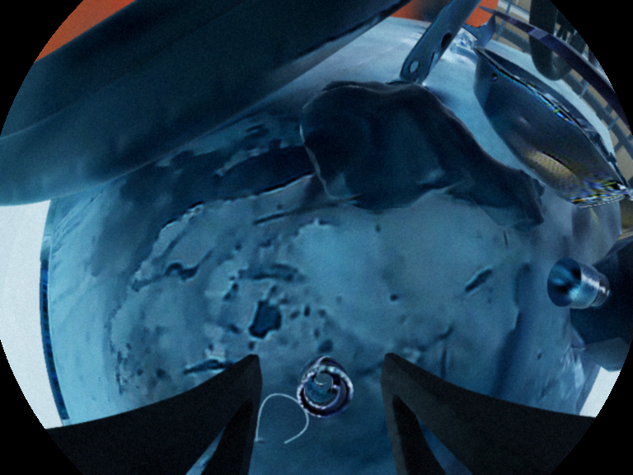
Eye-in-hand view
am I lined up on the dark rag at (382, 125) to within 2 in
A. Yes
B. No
B. No
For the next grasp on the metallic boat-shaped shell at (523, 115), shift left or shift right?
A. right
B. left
A. right
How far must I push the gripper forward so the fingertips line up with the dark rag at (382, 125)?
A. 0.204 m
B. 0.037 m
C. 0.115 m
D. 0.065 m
D. 0.065 m
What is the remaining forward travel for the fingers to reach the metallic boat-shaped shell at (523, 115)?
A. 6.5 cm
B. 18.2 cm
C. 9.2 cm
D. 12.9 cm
A. 6.5 cm
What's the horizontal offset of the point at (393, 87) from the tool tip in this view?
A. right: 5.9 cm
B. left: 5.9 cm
A. right: 5.9 cm
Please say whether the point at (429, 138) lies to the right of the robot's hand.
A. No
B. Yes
B. Yes
